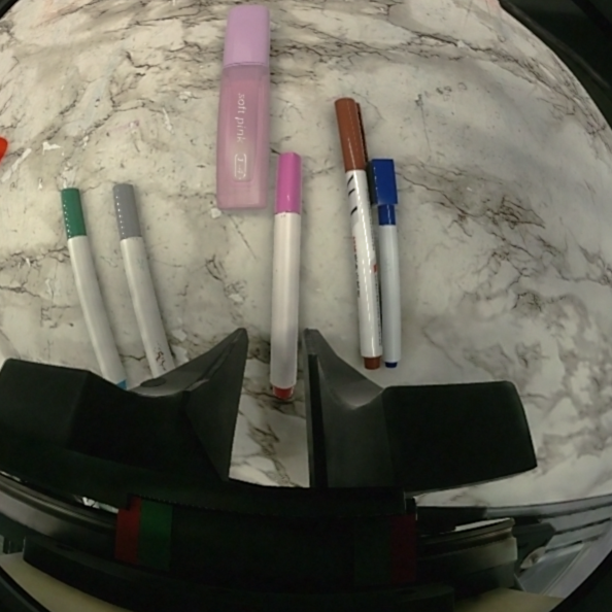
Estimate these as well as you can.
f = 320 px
### How much lateral travel brings the tool tip in line with the light purple cylinder located at (251, 41)? Reply in plain English.
Compared with the fingertips, the light purple cylinder located at (251, 41) sits off to the side by 1.6 cm to the left.

### How much reach is still needed along the approach axis to get level with the light purple cylinder located at (251, 41)? Reply in plain English.
Counting only the direction the gripper points, the light purple cylinder located at (251, 41) is ahead of the jaw tips by 10.5 cm.

### How far are the pincers' tips from the magenta cylinder located at (282, 200)? Reply in plain English.
From the end effector fingertips to the magenta cylinder located at (282, 200) it is 5.9 cm.

### Does the end effector have to travel left to line up with the pink highlighter pen located at (251, 105)? Answer yes or no.
yes

